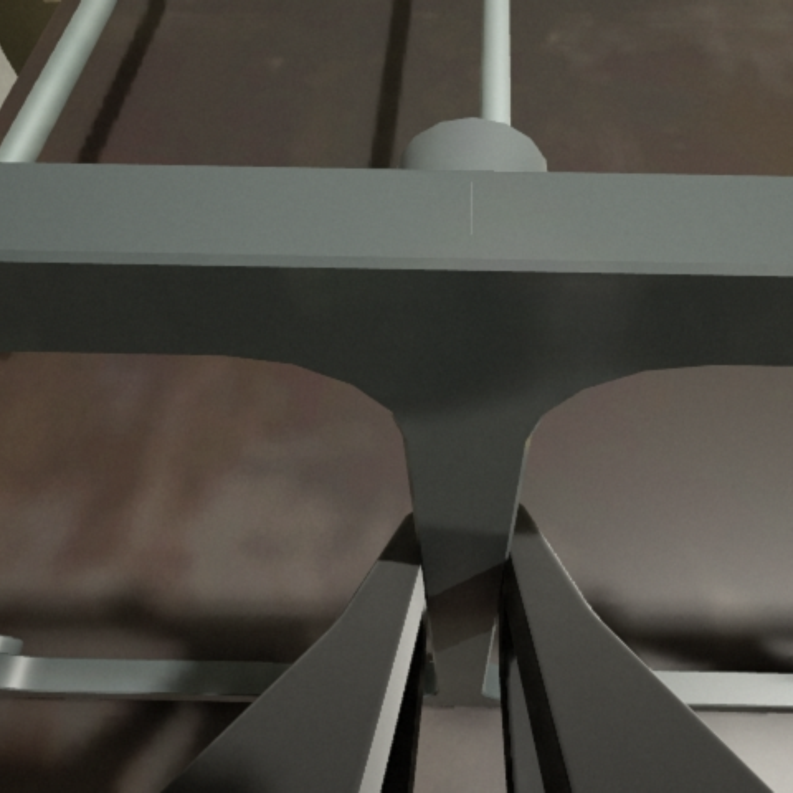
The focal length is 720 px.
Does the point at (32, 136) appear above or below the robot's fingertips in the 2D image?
above
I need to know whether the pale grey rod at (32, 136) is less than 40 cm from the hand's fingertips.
yes
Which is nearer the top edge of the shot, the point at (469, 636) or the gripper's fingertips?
the gripper's fingertips
